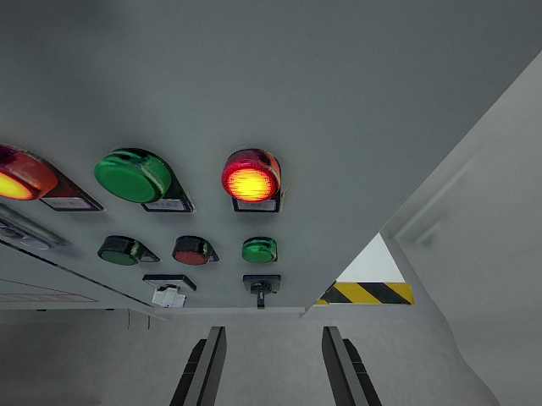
Need the camera-distance difference: the point at (x=54, y=368) minus the point at (x=257, y=189).
a) 88.5cm
b) 133.7cm
a) 88.5cm
Estimate depth: the point at (x=186, y=145).
a) 8.2cm
b) 16.6cm
c) 4.1cm
a) 8.2cm
Of the point at (x=132, y=210) and the point at (x=68, y=148), which is a longer way from the camera?
a) the point at (x=68, y=148)
b) the point at (x=132, y=210)
b) the point at (x=132, y=210)
